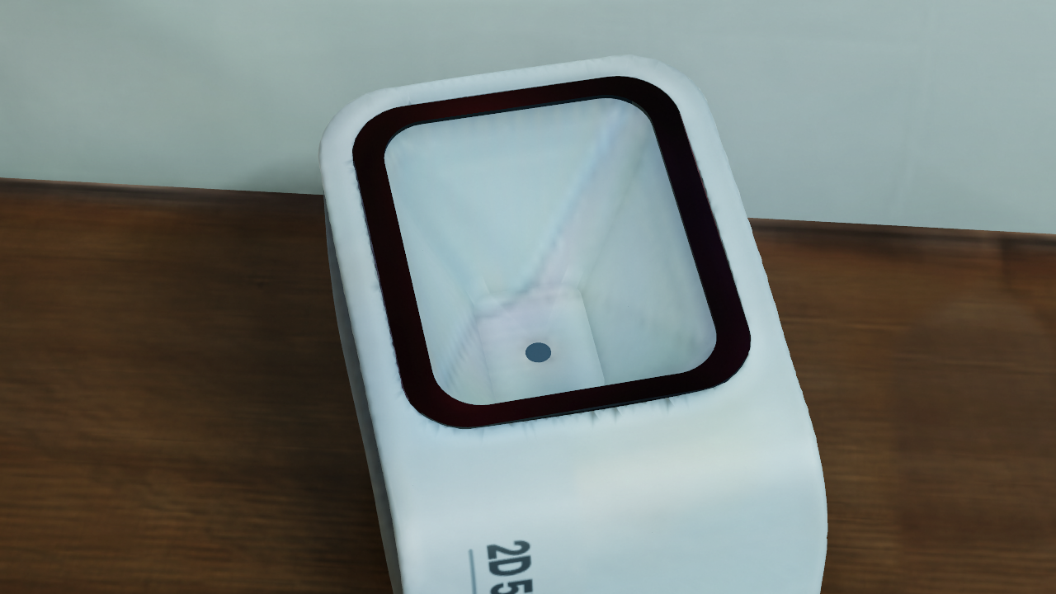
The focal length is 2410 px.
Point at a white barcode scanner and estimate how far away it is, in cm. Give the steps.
Position in the image: (469, 250)
Opposite edges: (349, 378), (777, 314)
Size in the image = sqrt((777 - 349)^2 + (378 - 314)^2) = 433 px
Physical size: about 9.0 cm
Depth = focal length * physical size / size in the image = 2410 * 9.0 / 433 = 50.1 cm
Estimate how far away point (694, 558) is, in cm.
49.0
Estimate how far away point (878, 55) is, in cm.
60.9
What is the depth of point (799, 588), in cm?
50.2
